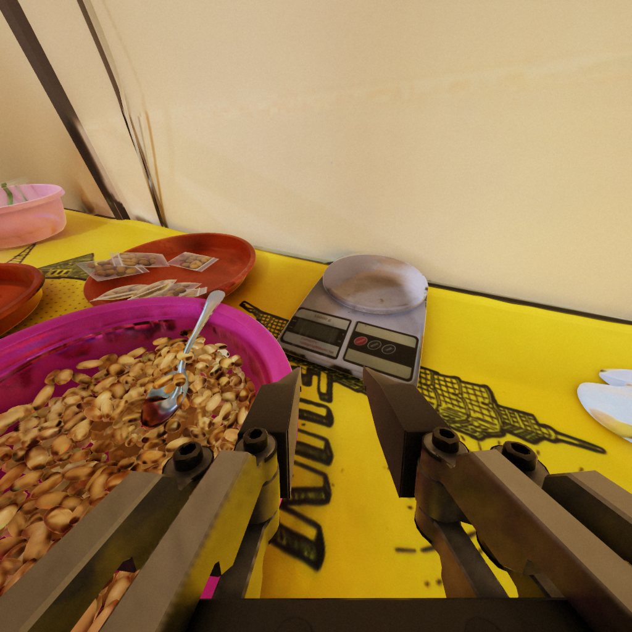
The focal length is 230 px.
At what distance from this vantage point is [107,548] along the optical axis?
1.11 inches

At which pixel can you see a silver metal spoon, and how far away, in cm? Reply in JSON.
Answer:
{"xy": [162, 405], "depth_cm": 17.9}

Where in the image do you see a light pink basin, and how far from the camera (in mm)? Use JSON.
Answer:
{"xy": [21, 220], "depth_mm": 472}

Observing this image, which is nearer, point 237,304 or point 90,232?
point 237,304

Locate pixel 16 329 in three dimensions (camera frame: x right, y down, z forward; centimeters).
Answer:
(-39.5, 1.8, 31.0)

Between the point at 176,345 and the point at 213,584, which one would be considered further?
the point at 176,345

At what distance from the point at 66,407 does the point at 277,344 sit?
0.612 ft

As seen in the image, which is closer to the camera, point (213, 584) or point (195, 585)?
point (195, 585)

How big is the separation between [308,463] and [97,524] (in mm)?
186

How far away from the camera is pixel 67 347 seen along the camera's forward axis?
0.668ft

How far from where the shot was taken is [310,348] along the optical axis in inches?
10.49

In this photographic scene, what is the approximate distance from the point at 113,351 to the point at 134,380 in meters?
0.052

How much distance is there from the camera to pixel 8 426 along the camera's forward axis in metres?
0.172

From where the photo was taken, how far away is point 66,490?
6.48 inches

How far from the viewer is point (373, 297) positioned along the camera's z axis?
30.6cm

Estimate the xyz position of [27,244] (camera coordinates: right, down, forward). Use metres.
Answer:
(-0.632, -0.156, 0.514)

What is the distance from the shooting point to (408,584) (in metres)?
0.140

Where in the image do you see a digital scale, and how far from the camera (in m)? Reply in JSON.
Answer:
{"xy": [360, 299], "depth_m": 0.304}

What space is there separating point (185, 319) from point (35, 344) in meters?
0.109

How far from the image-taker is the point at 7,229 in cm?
46.5

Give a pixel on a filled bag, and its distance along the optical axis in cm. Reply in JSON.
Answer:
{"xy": [153, 258], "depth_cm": 41.7}
